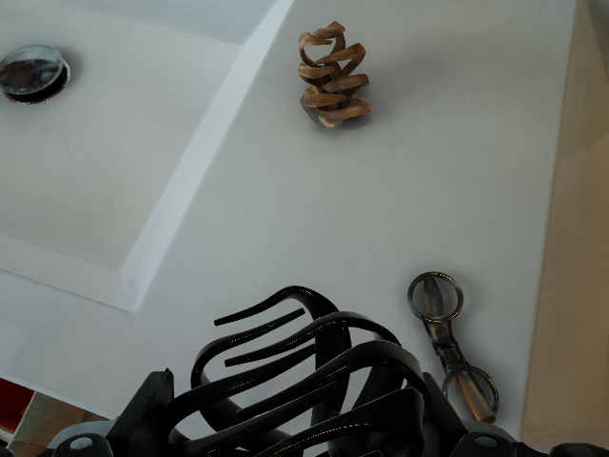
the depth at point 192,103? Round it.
19 in.
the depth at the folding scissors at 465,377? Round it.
9 in.
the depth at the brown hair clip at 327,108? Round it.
12 in.
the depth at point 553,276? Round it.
11 in.
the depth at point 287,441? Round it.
4 in.
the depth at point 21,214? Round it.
17 in.
